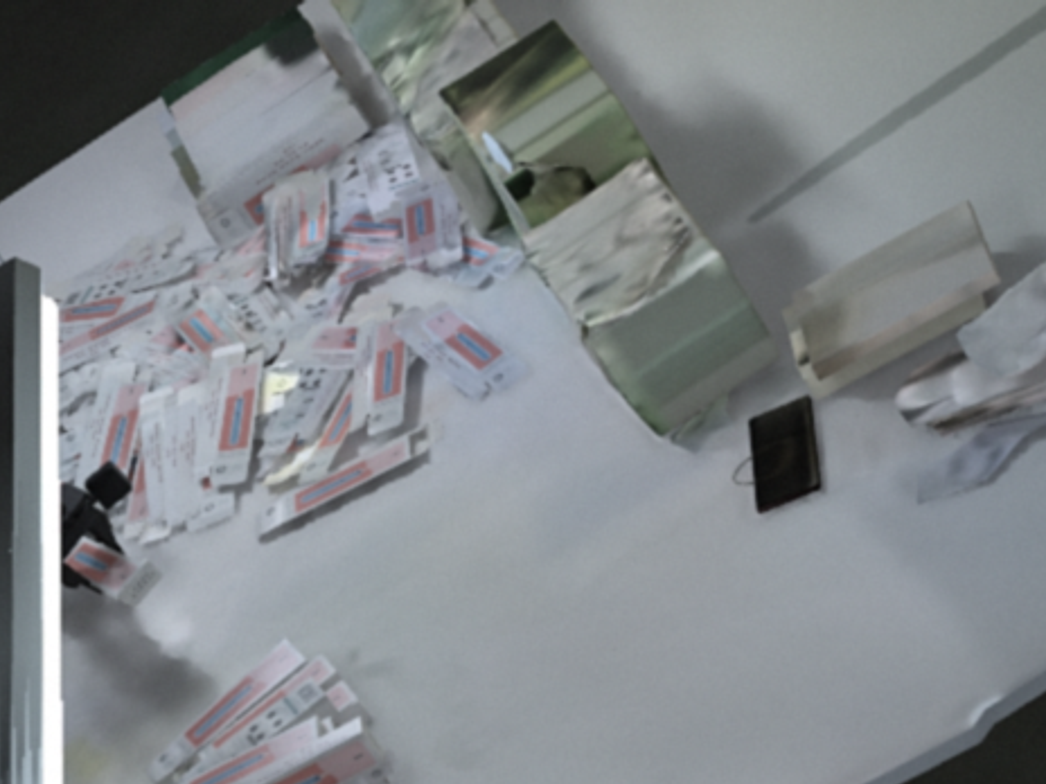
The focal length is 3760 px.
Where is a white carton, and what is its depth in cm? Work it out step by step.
Position in the image: (226, 154)
Edges: (193, 164), (342, 81)
Size in the image = √((342 - 193)² + (164 - 81)²) = 171 px
Real size ≈ 22.8 cm
Distance = focal length · real size / size in the image = 3760 · 22.8 / 171 = 501.3 cm
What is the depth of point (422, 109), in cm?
461.1
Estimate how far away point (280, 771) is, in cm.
379.5
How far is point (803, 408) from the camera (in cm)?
398.6
